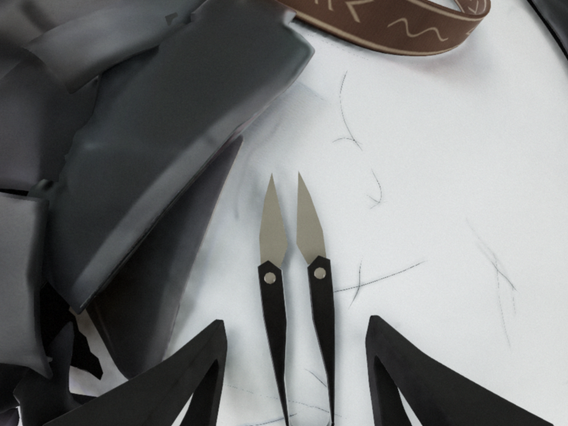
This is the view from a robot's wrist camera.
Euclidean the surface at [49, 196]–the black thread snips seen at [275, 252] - 8.4 cm
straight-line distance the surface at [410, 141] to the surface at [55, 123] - 14.0 cm
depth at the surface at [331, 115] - 12.7 cm
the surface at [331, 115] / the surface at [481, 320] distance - 11.0 cm
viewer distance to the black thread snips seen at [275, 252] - 11.3 cm
